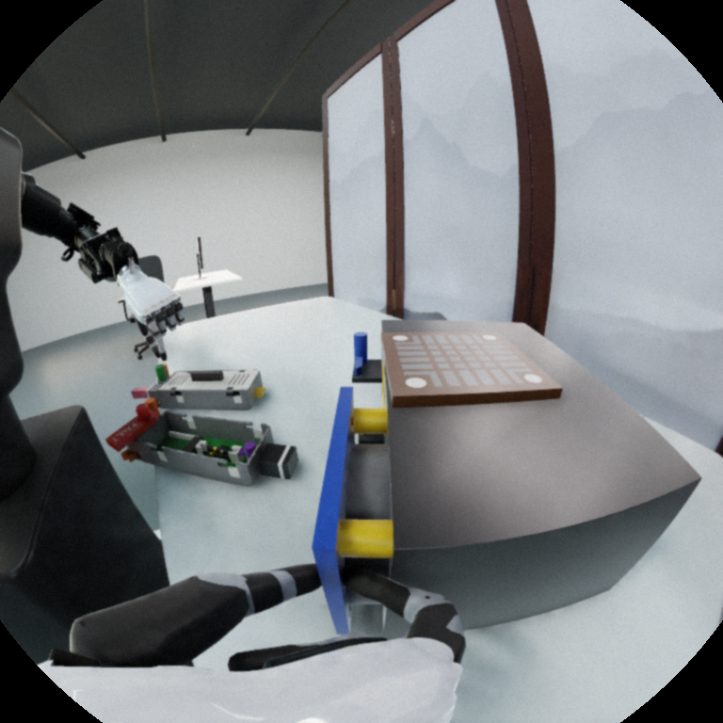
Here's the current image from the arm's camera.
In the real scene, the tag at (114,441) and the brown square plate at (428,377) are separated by 34.0cm, point to point.
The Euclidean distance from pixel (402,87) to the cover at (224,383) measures 94.0cm.
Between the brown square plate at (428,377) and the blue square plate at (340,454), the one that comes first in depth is the blue square plate.
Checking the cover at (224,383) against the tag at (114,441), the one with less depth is the tag.
